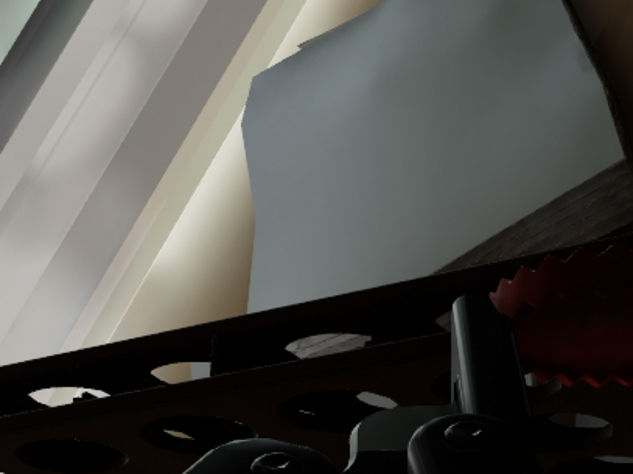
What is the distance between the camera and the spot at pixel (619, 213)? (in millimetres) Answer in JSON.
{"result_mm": 484}
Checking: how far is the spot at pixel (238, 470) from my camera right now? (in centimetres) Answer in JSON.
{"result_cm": 12.0}
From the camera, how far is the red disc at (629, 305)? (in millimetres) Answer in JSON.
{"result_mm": 157}
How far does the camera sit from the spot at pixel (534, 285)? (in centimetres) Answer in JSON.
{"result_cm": 15.4}
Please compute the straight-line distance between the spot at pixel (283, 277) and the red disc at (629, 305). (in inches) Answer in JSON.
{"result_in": 16.3}
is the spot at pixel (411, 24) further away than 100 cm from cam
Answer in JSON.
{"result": false}
